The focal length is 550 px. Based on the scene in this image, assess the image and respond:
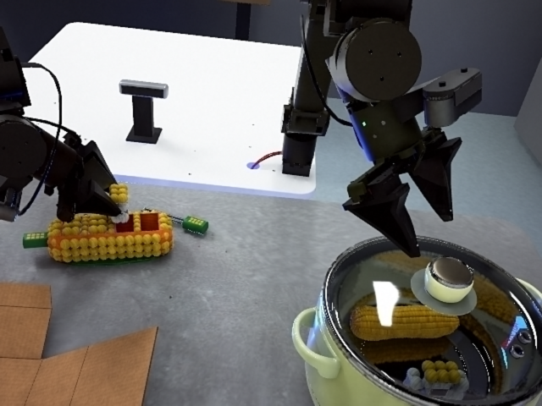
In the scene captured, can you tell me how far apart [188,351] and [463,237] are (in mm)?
509

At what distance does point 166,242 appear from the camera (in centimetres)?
79.3

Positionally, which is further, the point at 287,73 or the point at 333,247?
the point at 287,73

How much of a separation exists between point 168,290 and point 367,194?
383mm

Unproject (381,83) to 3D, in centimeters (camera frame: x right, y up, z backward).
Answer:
(8.9, 9.6, -44.0)

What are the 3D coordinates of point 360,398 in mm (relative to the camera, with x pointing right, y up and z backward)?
(87, -191, -536)

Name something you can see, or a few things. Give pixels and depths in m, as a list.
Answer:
- green block (194, 222): 0.860 m
- yellow white block (121, 196): 0.746 m
- electric pot (344, 389): 0.550 m

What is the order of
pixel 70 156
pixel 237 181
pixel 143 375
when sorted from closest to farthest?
pixel 143 375
pixel 70 156
pixel 237 181

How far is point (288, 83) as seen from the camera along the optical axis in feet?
4.452

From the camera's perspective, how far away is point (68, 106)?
1.156 metres

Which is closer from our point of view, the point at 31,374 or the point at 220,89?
the point at 31,374

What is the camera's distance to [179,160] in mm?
1032

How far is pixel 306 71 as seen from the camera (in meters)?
0.843

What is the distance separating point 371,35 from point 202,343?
440 mm

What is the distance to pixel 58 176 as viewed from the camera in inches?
26.93

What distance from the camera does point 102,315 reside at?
717mm

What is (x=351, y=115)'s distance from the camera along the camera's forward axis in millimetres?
522

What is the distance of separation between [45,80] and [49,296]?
0.719m
